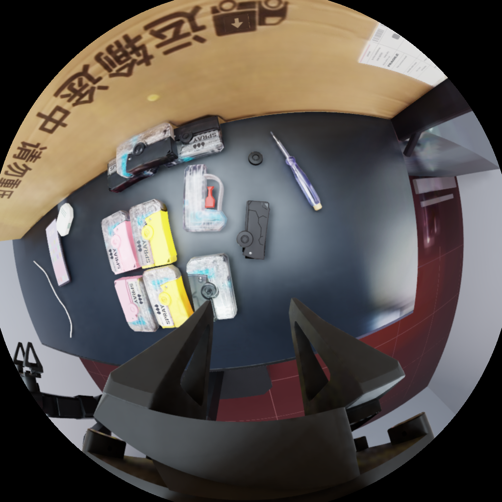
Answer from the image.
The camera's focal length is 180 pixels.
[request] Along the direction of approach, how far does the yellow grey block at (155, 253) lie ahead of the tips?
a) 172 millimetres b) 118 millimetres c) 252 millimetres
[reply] b
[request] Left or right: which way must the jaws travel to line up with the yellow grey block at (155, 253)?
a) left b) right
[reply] a
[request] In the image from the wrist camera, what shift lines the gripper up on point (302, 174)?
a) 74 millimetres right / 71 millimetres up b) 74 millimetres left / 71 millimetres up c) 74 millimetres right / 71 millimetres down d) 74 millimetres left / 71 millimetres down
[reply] a
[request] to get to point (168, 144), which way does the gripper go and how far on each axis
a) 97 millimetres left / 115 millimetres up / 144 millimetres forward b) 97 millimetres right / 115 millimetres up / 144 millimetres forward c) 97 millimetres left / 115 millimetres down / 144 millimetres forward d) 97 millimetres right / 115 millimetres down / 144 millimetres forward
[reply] a
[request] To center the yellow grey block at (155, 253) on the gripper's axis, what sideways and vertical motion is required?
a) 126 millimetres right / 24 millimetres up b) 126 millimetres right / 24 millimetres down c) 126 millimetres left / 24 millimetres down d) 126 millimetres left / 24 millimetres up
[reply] c
